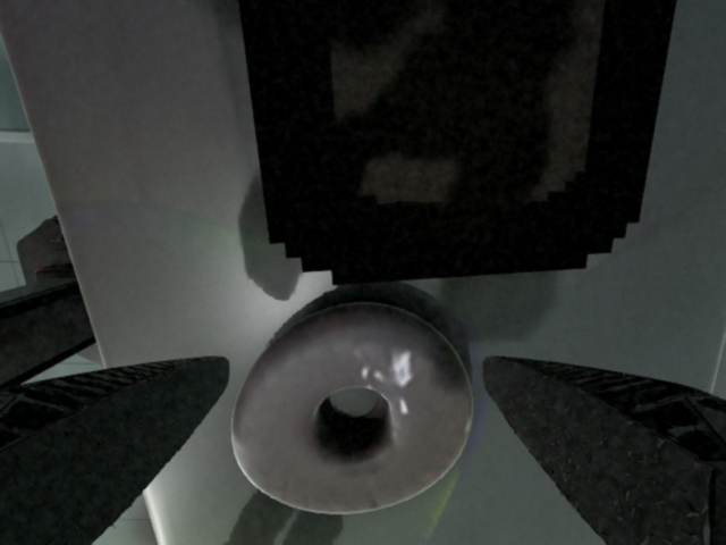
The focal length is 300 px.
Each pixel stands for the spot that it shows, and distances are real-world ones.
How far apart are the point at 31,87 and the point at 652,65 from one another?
14.56 inches

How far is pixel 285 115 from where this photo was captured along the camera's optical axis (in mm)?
225

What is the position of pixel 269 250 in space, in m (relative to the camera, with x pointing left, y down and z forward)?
(0.045, -0.011, 0.144)

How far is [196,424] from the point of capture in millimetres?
90

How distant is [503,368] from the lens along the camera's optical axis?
0.315ft

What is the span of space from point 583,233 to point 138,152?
30.6cm

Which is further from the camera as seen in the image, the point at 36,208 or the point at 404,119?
the point at 36,208

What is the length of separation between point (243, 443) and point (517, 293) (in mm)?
156

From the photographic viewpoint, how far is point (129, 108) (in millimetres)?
128

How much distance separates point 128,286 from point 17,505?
0.127m

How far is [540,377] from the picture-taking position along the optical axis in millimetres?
77

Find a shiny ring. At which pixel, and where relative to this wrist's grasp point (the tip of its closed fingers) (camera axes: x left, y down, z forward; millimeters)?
[327, 345], offset (13, -3, -2)

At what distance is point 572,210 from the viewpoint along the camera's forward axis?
24.3cm

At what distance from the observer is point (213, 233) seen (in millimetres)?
142

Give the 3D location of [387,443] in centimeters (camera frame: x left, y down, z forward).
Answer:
(-1.2, 8.4, 14.6)

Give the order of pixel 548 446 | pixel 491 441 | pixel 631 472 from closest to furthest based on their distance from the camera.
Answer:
pixel 631 472
pixel 548 446
pixel 491 441

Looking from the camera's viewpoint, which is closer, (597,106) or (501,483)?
(501,483)

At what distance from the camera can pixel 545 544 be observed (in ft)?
0.665
